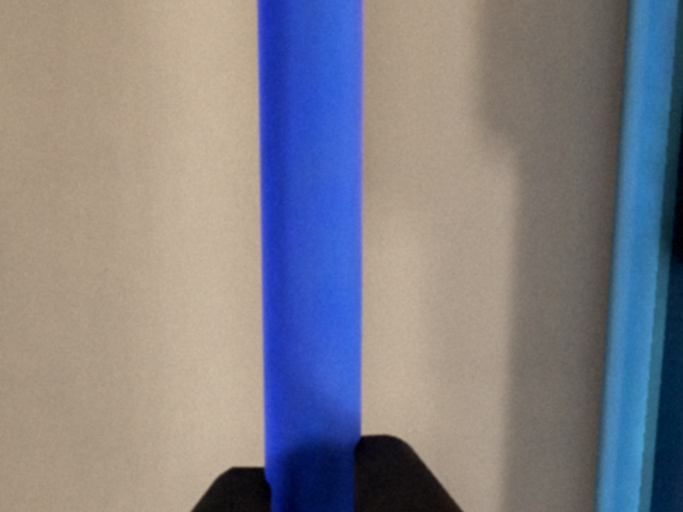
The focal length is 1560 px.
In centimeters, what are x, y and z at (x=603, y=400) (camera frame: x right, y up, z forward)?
(2.4, -1.3, 14.5)

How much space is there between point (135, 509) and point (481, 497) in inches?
1.31

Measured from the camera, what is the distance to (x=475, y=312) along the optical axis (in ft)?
0.47

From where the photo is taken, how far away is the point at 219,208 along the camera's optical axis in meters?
0.14

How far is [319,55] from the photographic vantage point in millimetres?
82

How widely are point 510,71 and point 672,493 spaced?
1.57 inches

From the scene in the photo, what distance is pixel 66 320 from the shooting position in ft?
0.47

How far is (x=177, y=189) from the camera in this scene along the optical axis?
14.0cm

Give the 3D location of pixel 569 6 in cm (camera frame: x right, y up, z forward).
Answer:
(2.0, 2.2, 13.6)

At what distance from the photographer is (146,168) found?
0.14 m

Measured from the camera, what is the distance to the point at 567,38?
0.450 ft

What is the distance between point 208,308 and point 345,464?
0.181ft

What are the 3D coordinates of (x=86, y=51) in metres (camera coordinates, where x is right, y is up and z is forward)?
(-0.022, 0.018, 0.136)

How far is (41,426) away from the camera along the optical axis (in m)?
0.15

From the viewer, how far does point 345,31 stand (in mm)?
82

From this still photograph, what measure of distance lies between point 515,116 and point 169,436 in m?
0.04
